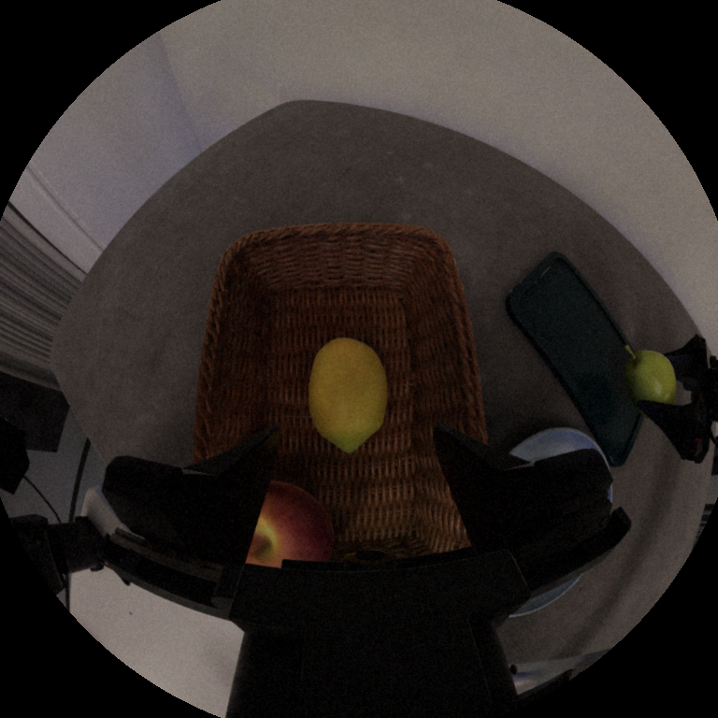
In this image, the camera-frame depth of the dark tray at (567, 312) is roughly 0.248m.
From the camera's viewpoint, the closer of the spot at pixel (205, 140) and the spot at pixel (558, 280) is the spot at pixel (558, 280).
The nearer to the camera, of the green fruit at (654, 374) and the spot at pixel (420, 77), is the green fruit at (654, 374).
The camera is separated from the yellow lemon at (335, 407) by 0.155m.
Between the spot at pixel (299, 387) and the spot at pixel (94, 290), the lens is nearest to the spot at pixel (299, 387).
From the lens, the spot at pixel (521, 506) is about 0.061m away.
